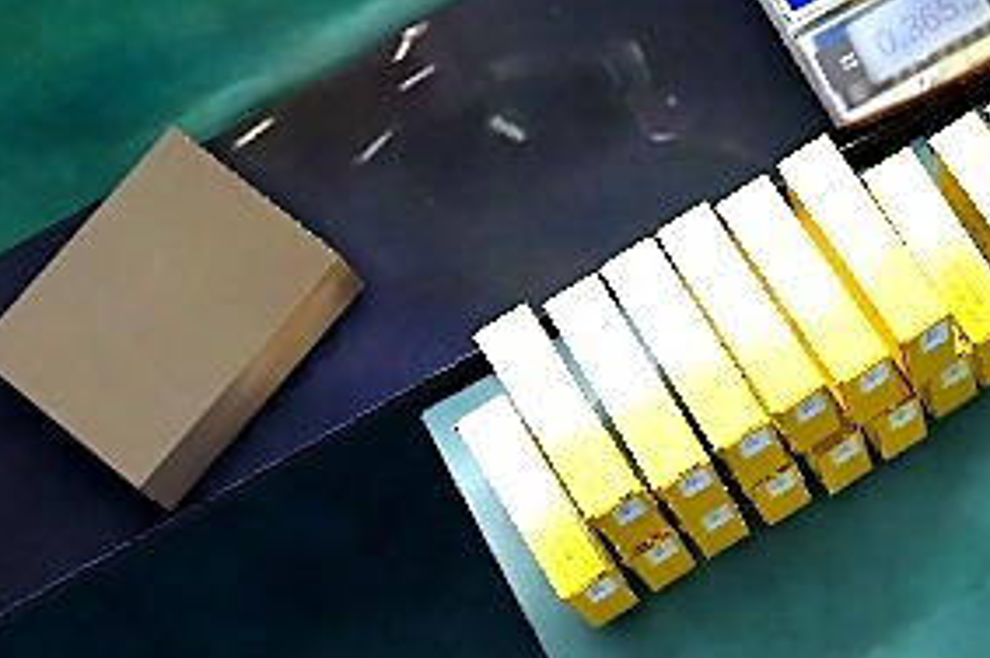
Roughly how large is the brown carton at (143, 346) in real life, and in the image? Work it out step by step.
Real span ≈ 28.8 cm
Opposite edges: (70, 432), (269, 201)
Apparent span = √((269 - 70)² + (432 - 201)²) = 305 px
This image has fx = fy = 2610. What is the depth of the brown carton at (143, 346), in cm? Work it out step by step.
Depth = focal length × real span / apparent span = 2610 × 28.8 / 305 = 246.5 cm
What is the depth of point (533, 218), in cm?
258.9
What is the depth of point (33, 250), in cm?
261.9
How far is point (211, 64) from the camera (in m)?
2.66
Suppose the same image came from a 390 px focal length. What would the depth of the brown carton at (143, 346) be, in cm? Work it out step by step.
Depth = focal length × real span / apparent span = 390 × 28.8 / 305 = 36.8 cm
